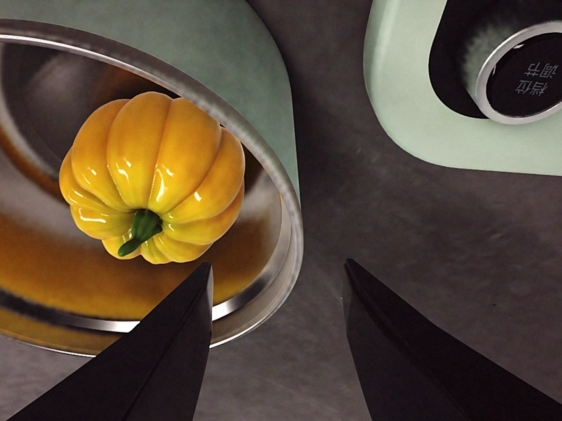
Question: Identify whichever of the yellow pumpkin @ (127,159) and point (70,303) lies farther from the camera.
Answer: point (70,303)

Question: I need the actual distance from point (70,303) to the yellow pumpkin @ (127,159), not the on-screen one.
Answer: about 8.8 centimetres

Question: Quick one: point (206,23) or point (456,272), which is farther out from the camera?
Answer: point (456,272)

